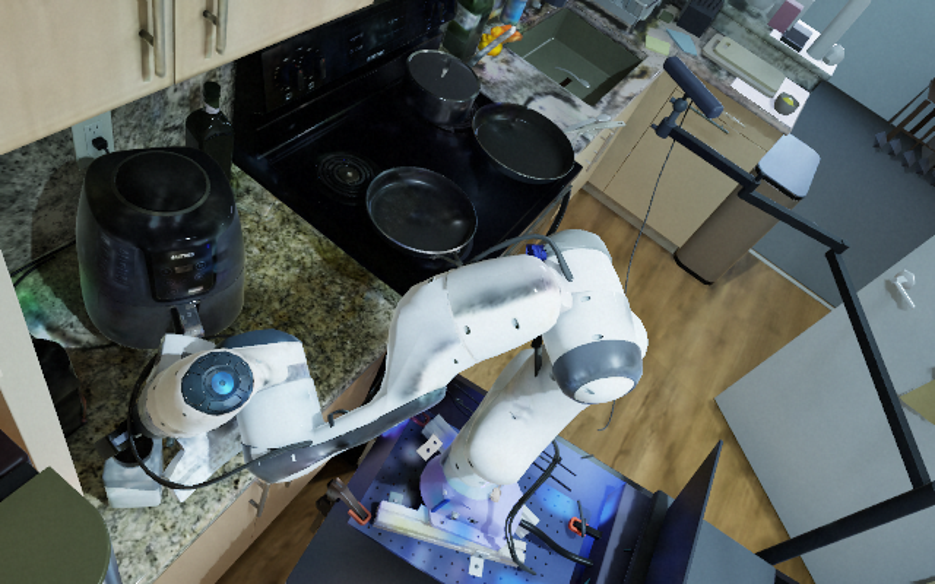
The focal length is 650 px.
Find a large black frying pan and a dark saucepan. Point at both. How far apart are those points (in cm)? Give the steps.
Large black frying pan: at (449, 218), depth: about 159.9 cm
Dark saucepan: at (446, 114), depth: about 177.6 cm
Gap in the image plane: about 30.6 cm
Depth gap = 177.6 - 159.9 = 17.7 cm
Distance = sqrt(gap in the image plane^2 + depth gap^2) = sqrt(30.6^2 + 17.7^2) = 35.4 cm
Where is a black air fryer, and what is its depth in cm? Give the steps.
Pixel: (129, 229)
Edge pixels: (76, 248), (236, 208)
Size in the image = sqrt((236 - 76)^2 + (248 - 208)^2) = 165 px
Real size: about 26.9 cm
Depth = focal length * real size / size in the image = 650 * 26.9 / 165 = 106.0 cm
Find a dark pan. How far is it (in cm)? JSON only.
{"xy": [504, 137], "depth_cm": 187.4}
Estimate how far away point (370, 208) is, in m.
1.524
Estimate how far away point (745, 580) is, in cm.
135.4
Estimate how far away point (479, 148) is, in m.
1.761
